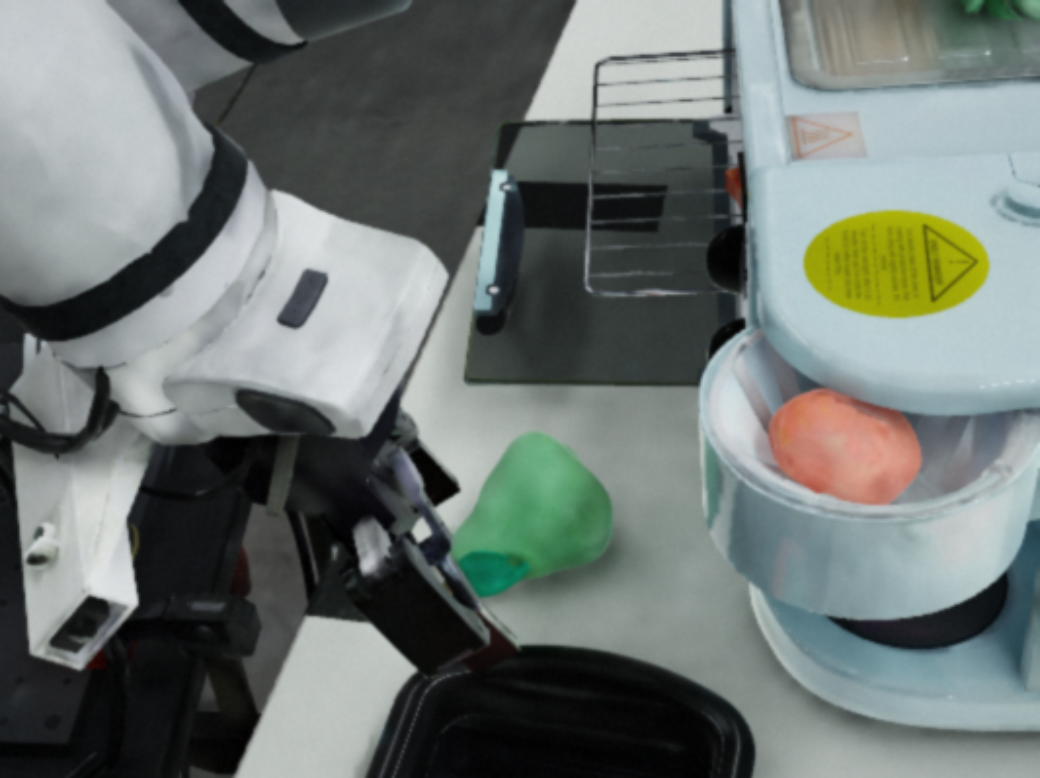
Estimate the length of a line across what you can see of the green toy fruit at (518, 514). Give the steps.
Actual size ~ 5.7 cm
Edges: (487, 476), (563, 569)
Size in pixels = sqrt((563 - 487)**2 + (569 - 476)**2) = 120 px
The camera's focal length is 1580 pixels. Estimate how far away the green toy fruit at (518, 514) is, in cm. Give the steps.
Depth = focal length * actual size / size in pixels = 1580 * 5.7 / 120 = 75.0 cm
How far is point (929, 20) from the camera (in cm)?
72.7
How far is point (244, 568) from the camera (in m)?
1.074
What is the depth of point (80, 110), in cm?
43.5
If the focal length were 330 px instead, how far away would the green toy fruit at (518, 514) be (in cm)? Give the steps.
Depth = focal length * actual size / size in pixels = 330 * 5.7 / 120 = 15.7 cm
